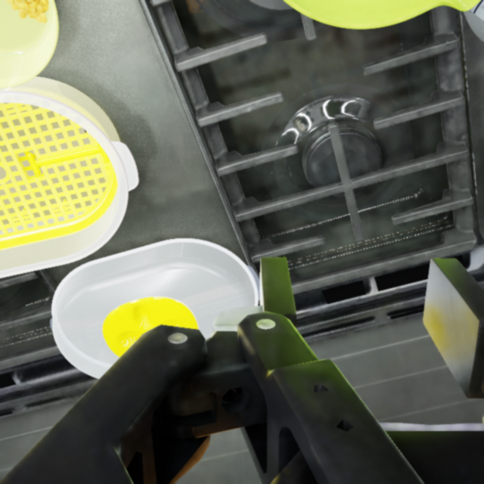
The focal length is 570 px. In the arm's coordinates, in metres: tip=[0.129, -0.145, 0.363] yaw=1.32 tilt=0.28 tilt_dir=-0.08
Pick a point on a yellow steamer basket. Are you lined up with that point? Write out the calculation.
Yellow steamer basket: pixel (85, 155)
Where the gripper would land: above the picture
Offset right in the picture ≈ -0.169 m
Offset up in the picture ≈ -0.147 m
Picture right, in the arm's axes = (cos(yaw), sin(yaw)) = (cos(1.32), sin(1.32)) = (0.248, 0.969)
Picture up, in the arm's axes = (-sin(yaw), cos(yaw)) = (-0.969, 0.248)
Move = offset right × picture right + offset up × picture up = -0.169 × (0.248, 0.969) + (-0.147) × (-0.969, 0.248) = (0.101, -0.200) m
Target = tip + move = (0.129, -0.145) + (0.101, -0.200) = (0.230, -0.345) m
Length of the move = √(0.101² + (-0.200)²) = 0.224 m
Lined up (within 0.02 m)? 0.224 ≥ 0.02, so no
